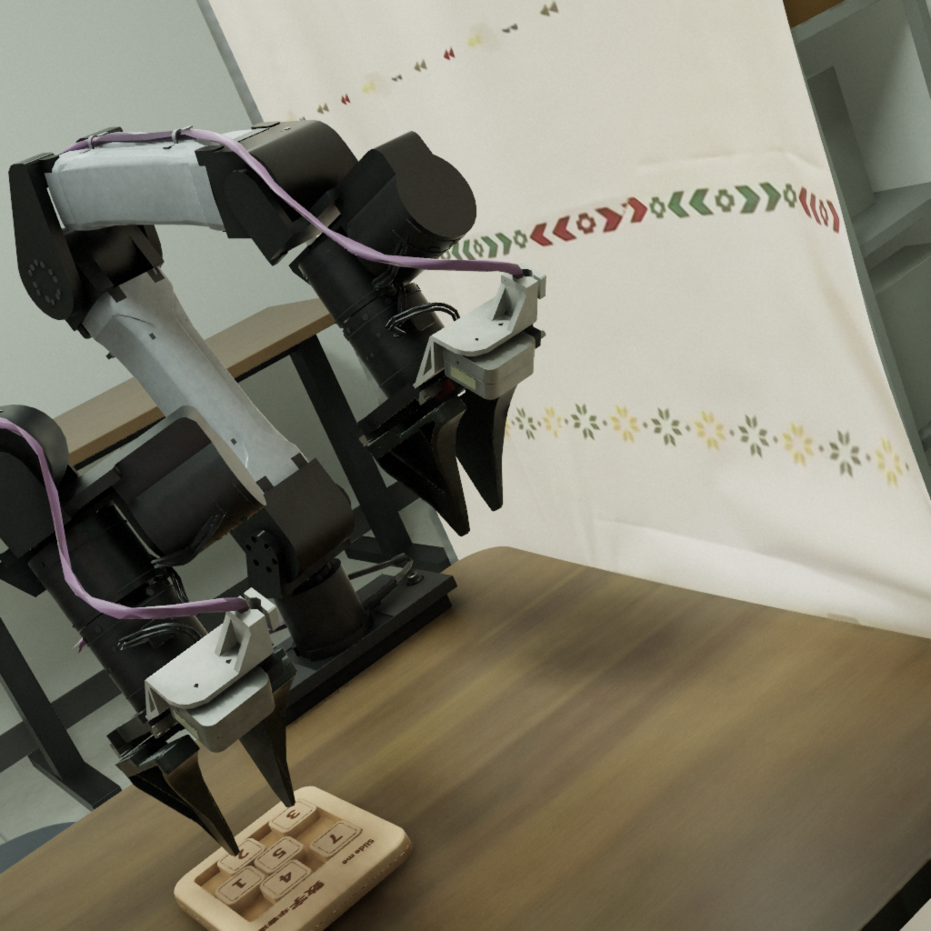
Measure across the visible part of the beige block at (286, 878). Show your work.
Physical span ≈ 2.9 cm
Edge pixels: (264, 896), (304, 864)
Apparent span = √((304 − 264)² + (896 − 864)²) = 51 px
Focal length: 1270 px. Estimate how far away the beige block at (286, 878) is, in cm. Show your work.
Depth = focal length × physical span ÷ apparent span = 1270 × 2.9 ÷ 51 = 72.2 cm
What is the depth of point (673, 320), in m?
0.845
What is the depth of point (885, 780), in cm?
64.5
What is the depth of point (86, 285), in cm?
95.3
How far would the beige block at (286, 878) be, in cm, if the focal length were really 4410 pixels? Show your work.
Depth = focal length × physical span ÷ apparent span = 4410 × 2.9 ÷ 51 = 250.8 cm
